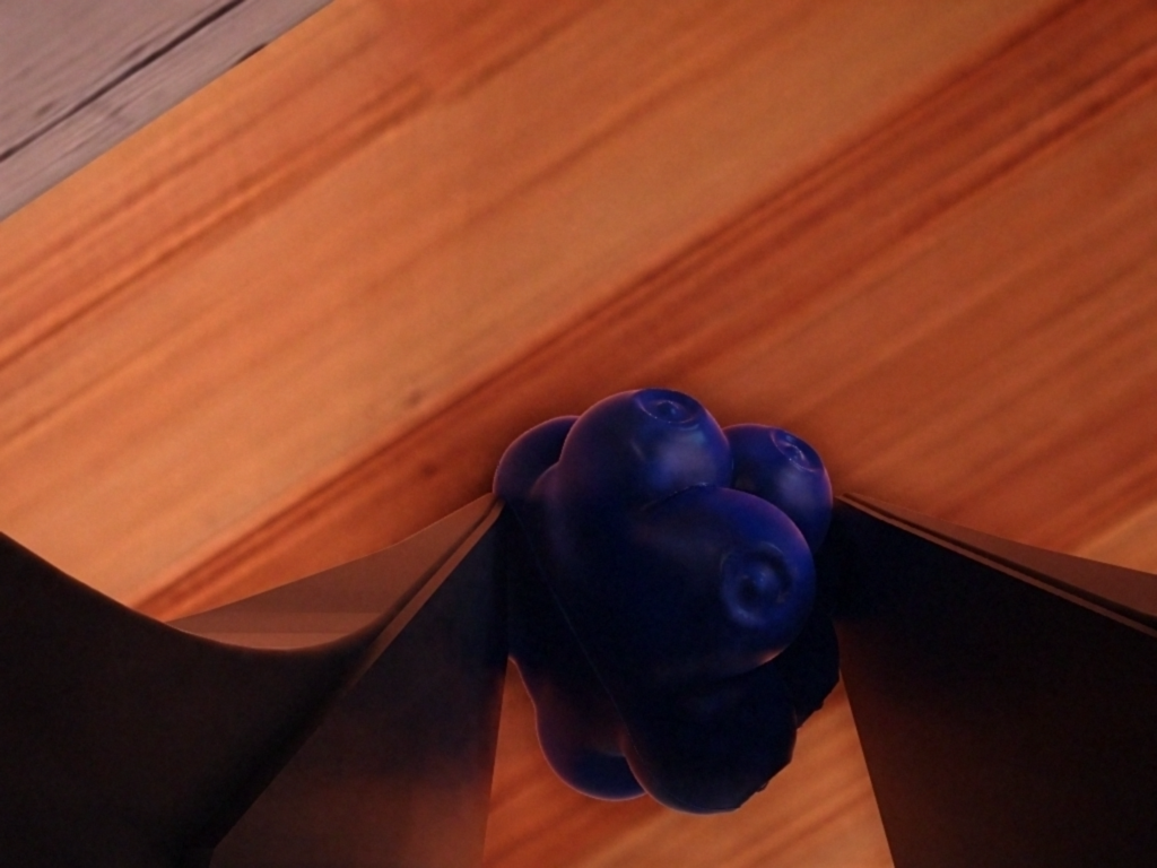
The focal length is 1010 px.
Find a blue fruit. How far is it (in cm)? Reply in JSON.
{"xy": [667, 510], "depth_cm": 9.2}
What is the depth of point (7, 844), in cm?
2.2
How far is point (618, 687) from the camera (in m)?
0.10
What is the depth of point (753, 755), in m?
0.09
